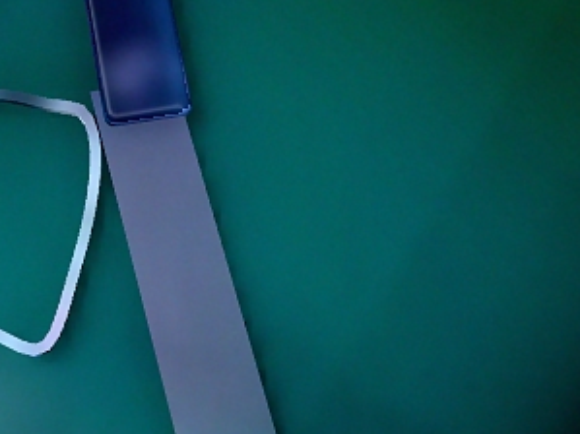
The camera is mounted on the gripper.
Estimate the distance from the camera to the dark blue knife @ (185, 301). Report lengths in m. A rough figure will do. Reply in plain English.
That's 0.17 m.
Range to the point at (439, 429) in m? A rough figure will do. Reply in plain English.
0.17 m or so.
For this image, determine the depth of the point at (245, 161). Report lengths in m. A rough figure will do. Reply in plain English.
Its depth is about 0.18 m.
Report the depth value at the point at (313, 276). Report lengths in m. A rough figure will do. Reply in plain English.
Maybe 0.17 m.
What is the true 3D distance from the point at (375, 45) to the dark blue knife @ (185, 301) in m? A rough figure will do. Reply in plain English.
Around 0.06 m.
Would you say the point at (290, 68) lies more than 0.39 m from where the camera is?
no
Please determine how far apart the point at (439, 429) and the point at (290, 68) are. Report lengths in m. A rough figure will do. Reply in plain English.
That's roughly 0.07 m.
